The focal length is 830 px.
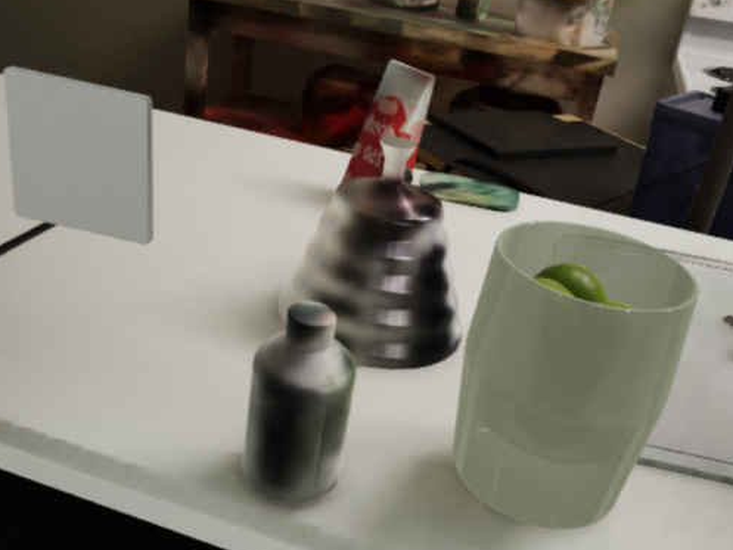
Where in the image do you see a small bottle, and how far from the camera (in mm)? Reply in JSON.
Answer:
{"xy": [307, 460], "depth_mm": 472}

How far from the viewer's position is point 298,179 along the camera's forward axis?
0.963 metres

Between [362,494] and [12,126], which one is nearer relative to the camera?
[12,126]

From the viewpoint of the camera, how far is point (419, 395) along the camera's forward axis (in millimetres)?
607

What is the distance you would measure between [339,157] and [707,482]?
2.043ft

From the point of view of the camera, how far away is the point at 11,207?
2.577 ft

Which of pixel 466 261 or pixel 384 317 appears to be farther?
pixel 466 261

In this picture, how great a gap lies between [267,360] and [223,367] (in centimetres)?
15.0

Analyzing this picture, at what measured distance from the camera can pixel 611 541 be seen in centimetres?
50.2

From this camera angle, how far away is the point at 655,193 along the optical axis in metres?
1.439

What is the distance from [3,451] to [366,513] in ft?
0.729

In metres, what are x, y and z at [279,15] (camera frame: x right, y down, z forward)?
(-0.246, -0.732, 2.324)

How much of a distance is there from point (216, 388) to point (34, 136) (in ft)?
0.758

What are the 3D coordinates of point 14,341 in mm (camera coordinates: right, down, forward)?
(-255, 48, 590)

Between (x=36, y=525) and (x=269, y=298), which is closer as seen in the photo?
(x=36, y=525)

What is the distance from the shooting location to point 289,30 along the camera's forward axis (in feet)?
7.652

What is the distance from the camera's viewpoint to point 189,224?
809 millimetres

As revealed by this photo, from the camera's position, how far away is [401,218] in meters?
0.615
